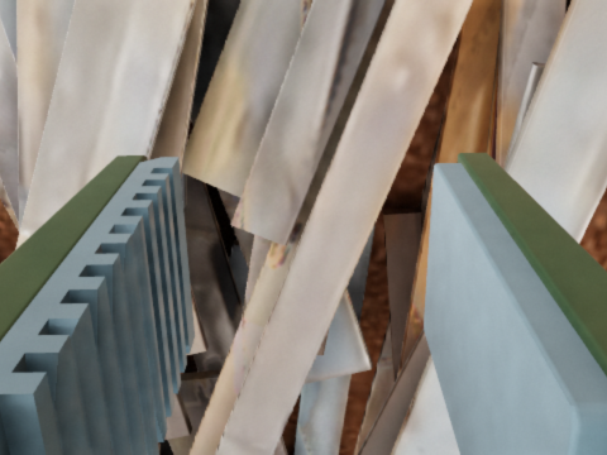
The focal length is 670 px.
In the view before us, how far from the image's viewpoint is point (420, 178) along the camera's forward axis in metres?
0.255

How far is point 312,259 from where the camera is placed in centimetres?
21.8

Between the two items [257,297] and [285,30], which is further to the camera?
[257,297]

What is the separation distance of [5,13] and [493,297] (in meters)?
0.193

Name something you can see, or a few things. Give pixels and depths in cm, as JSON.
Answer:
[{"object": "long narrow bar", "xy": [374, 167], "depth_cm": 20.5}]

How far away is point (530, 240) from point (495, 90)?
180 mm

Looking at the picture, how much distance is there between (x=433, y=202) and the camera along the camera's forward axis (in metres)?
0.078

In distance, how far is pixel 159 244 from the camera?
2.71 inches

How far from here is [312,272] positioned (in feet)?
0.721

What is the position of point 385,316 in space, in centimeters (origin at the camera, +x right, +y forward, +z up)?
(3.4, 28.1, -3.7)

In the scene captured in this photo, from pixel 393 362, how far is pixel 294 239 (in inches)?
3.39

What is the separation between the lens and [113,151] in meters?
0.196

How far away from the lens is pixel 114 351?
0.171ft

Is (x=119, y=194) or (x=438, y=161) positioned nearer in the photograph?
(x=119, y=194)

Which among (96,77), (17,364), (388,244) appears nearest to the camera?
(17,364)

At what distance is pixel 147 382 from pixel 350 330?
200mm

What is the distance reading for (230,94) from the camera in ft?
0.675

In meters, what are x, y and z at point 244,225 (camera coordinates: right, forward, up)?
(-0.019, 0.216, 0.001)
